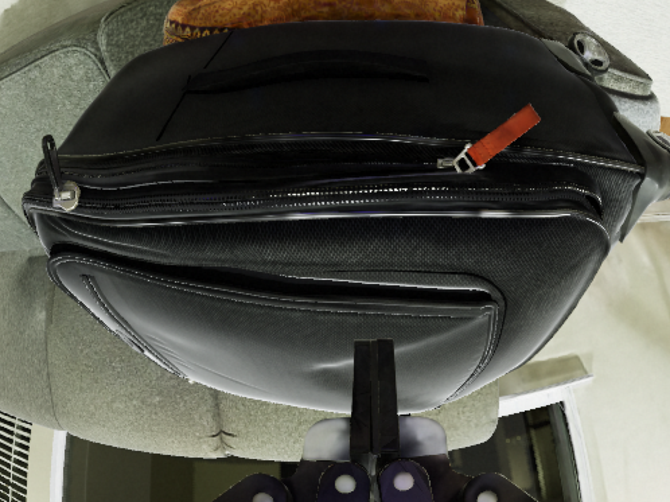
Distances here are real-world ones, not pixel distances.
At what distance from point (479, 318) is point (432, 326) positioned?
0.097ft

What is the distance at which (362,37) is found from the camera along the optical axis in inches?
9.82

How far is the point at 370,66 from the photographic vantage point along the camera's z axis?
0.677 ft

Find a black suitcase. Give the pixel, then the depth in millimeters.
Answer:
(163, 206), 169 millimeters

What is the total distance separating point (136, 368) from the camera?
0.756 meters

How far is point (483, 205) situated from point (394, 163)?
0.166 ft

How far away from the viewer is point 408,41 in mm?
240

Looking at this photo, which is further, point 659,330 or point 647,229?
point 647,229

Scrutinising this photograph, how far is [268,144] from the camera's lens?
170 millimetres

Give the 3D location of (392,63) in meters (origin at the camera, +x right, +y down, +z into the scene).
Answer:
(0.036, -0.124, 0.207)

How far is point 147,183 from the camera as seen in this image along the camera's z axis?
16.7 centimetres

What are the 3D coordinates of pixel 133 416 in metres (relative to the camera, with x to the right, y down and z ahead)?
(-0.524, 0.424, 0.734)

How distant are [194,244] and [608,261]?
1.613 m

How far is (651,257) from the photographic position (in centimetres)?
116.5

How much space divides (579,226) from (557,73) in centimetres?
15.2

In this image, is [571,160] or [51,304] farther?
[51,304]

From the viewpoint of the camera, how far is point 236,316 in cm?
20.1

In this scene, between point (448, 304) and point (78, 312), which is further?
point (78, 312)
